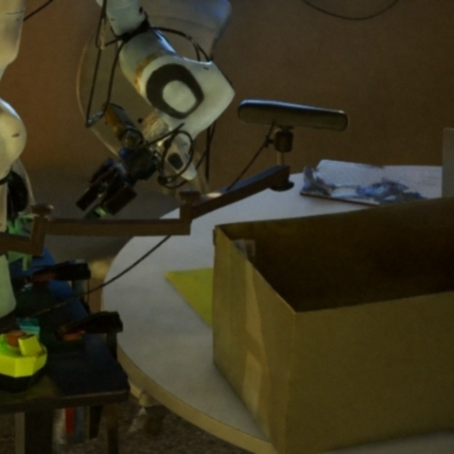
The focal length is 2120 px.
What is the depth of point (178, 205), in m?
4.970
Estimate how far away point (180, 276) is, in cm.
399.7
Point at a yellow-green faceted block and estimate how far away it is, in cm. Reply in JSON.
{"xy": [11, 357], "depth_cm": 336.6}
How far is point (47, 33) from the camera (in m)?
5.101
